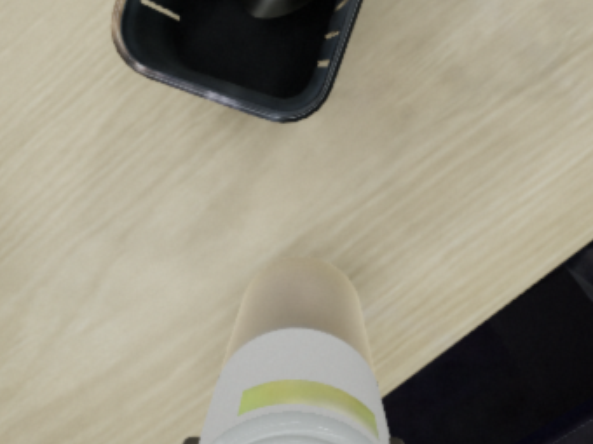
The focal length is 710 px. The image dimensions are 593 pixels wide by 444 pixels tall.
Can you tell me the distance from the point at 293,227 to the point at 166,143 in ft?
0.217

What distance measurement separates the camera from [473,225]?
1.020 ft

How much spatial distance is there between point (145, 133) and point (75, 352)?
0.106 meters

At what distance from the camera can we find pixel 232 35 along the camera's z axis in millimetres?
265

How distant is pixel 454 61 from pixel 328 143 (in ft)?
0.209

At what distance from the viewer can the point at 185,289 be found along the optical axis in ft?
1.047

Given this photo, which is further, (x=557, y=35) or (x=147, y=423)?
(x=147, y=423)

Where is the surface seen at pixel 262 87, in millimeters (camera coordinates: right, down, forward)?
(-13, -51, 269)

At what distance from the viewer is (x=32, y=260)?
1.043ft

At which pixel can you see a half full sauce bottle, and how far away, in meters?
[292, 319], 0.209 meters

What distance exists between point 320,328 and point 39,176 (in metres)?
0.167

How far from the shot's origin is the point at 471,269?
1.033ft

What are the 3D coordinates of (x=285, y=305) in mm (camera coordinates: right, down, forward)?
(-3, 26, 222)

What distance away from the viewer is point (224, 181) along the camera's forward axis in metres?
0.309

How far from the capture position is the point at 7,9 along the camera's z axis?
297 millimetres

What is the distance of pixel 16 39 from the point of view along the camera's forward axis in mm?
299
